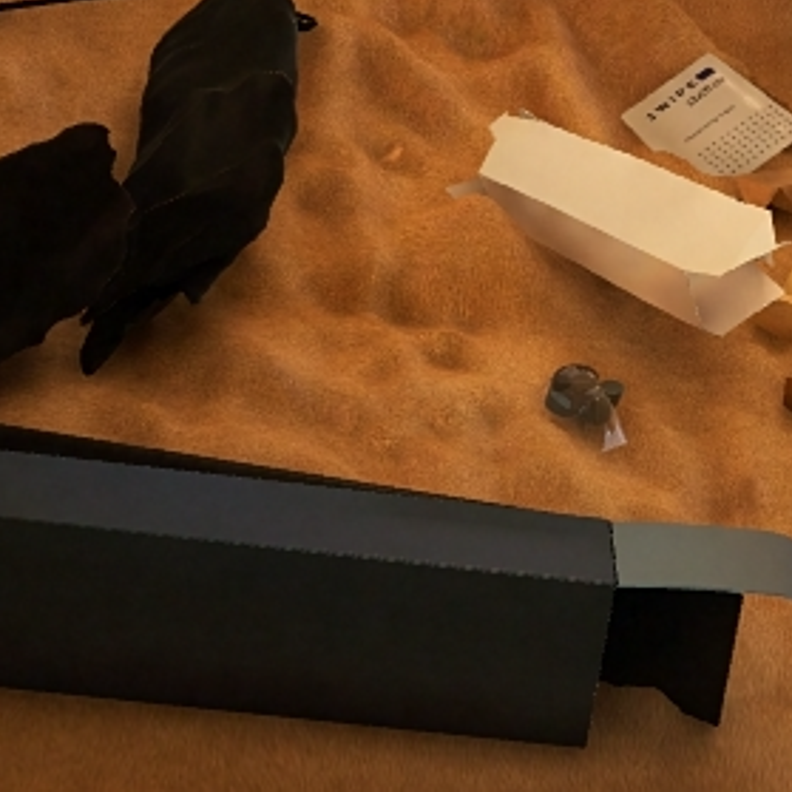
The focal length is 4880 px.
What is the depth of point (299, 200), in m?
2.403
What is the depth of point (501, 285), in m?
2.353
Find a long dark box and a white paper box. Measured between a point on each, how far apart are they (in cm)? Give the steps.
Long dark box: at (376, 611), depth ≈ 203.1 cm
White paper box: at (677, 273), depth ≈ 231.4 cm
Difference in the image plane ≈ 17.1 cm
Depth difference = 231.4 - 203.1 = 28.3 cm
Distance = sqrt(difference in the image plane^2 + depth difference^2) = sqrt(17.1^2 + 28.3^2) = 33.1 cm
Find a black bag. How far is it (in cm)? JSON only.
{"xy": [202, 61], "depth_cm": 240.2}
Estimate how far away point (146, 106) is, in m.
2.404
